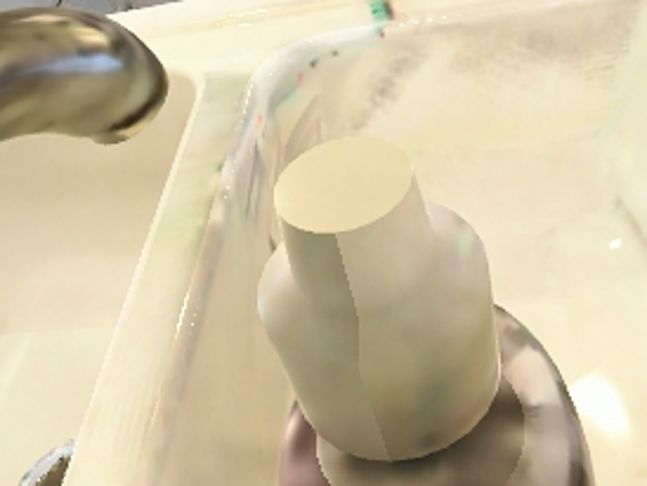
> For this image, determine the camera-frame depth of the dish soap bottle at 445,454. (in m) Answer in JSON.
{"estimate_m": 0.095}
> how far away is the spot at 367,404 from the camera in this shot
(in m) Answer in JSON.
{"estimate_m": 0.084}
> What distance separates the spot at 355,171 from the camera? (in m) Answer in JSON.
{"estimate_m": 0.080}
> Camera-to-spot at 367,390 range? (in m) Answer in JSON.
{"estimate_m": 0.082}
